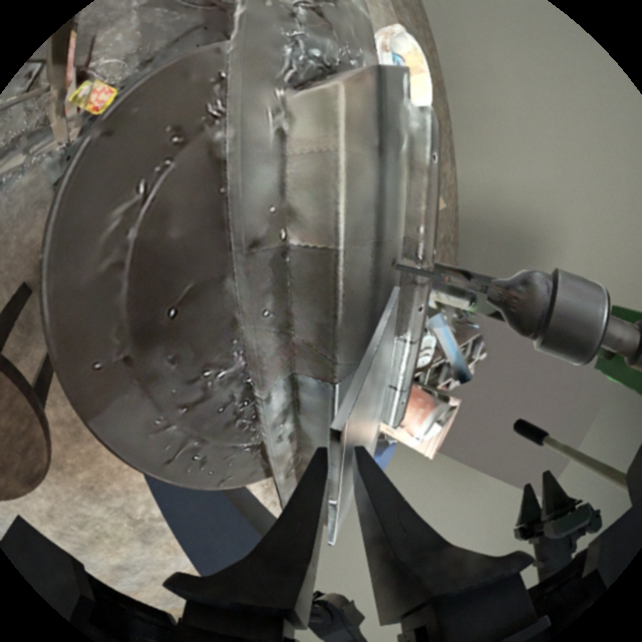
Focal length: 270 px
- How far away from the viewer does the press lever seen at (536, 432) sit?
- 23.5 centimeters
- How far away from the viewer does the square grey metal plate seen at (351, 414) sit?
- 8.0 centimeters
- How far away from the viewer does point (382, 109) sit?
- 11.1 centimeters
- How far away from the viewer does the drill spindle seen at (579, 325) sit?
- 7.8 centimeters
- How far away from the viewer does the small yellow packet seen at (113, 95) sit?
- 31.8 centimeters
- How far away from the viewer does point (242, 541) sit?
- 29.8 centimeters
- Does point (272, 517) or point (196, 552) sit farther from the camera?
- point (272, 517)
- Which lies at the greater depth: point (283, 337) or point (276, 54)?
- point (283, 337)
